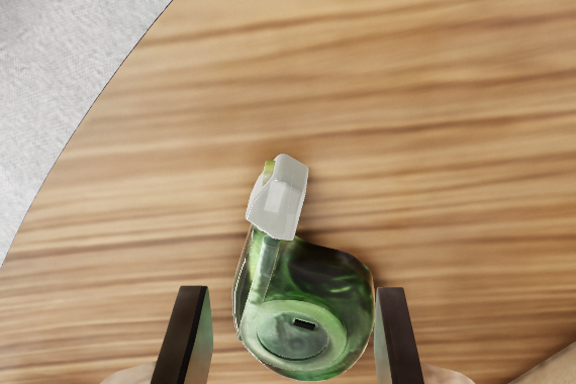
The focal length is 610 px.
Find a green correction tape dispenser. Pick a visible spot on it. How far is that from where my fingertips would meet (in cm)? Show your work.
Where the fingertips would meet: at (292, 310), depth ≈ 16.2 cm
Green correction tape dispenser: at (285, 283), depth ≈ 17.7 cm
Forward = object depth - fingertip depth = 17.7 - 16.2 = 1.5 cm
Right of the fingertips ≈ -0.3 cm
Down from the fingertips ≈ -0.5 cm
Total distance = √(forward² + right² + down²) = √(1.5² + (-0.3)² + (-0.5)²) = 1.6 cm
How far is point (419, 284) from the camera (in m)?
0.185
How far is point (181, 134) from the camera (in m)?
0.159
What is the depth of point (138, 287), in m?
0.195
